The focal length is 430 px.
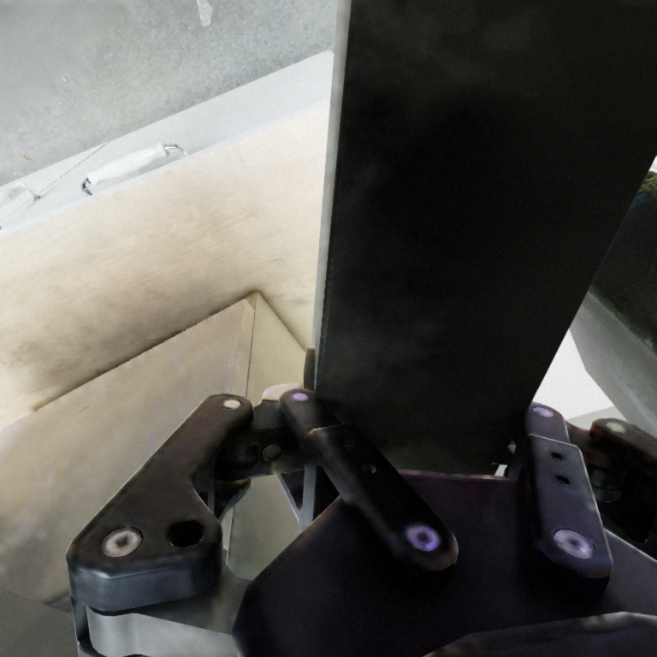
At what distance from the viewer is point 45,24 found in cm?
104.7

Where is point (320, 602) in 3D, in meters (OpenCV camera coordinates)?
(-0.001, 0.041, 0.065)

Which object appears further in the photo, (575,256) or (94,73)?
(94,73)

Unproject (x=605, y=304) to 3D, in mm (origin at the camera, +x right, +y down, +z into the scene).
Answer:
(372, -33, 577)

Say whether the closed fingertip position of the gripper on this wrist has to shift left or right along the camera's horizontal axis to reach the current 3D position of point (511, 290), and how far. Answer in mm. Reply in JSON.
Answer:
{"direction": "right", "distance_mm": 18}

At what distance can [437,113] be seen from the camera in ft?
0.257

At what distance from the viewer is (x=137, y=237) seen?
1.522 feet

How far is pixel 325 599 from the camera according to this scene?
0.066 metres

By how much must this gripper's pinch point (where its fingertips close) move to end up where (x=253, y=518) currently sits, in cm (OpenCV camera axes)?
(-7.8, 11.6, 13.2)

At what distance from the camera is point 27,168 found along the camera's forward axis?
4.059 feet

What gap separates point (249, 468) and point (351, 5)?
0.104 meters

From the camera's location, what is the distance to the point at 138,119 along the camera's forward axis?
3.883 feet

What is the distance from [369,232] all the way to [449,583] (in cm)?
6.7

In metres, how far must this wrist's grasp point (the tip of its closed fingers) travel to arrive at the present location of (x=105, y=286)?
0.434

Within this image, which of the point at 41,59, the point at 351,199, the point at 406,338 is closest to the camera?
the point at 351,199

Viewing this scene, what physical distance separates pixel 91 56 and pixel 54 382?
3.121 feet

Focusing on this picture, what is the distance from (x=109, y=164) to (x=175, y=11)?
817 mm

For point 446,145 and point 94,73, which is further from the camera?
point 94,73

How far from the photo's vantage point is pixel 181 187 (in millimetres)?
436

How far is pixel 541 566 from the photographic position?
0.233ft

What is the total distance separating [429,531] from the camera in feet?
0.233

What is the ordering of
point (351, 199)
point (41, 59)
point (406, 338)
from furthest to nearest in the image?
point (41, 59), point (406, 338), point (351, 199)

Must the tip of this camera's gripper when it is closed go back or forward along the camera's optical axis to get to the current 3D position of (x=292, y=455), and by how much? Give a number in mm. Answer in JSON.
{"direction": "back", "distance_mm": 53}

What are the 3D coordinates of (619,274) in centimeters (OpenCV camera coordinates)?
(40.1, -7.5, 59.1)

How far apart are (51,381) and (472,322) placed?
0.622 metres

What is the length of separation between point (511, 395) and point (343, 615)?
0.258 feet

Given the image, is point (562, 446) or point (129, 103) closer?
point (562, 446)
